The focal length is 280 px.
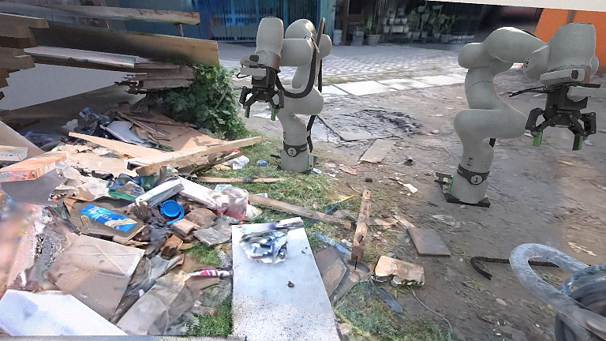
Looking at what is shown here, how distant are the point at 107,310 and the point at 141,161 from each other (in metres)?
0.554

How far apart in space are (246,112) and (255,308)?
0.607 metres

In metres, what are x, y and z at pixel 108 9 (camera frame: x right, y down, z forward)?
(-0.813, -0.674, 1.154)

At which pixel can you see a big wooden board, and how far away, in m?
[115,39], 1.241 m

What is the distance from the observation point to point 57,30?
3.833ft

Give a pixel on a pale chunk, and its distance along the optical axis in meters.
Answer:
(411, 271), 0.832 meters

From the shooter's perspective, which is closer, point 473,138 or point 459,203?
point 473,138

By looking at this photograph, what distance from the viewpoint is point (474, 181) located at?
3.798 ft

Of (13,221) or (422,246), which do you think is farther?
(422,246)

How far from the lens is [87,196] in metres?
0.852

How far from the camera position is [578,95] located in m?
0.675

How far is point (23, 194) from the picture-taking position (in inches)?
23.17

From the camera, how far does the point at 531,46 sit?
0.969 metres

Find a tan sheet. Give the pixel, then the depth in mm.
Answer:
[104, 265], 679 mm

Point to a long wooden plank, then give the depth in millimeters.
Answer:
(101, 13), 1131 millimeters

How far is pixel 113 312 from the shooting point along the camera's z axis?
23.87 inches

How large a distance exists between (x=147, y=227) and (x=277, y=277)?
0.416 m

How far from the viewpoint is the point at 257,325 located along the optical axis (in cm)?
62.3

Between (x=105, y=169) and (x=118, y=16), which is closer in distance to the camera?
(x=105, y=169)

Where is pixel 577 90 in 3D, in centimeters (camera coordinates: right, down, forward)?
(67.0, -19.5, 67.3)

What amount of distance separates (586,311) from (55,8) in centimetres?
174.6

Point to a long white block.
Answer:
(153, 192)
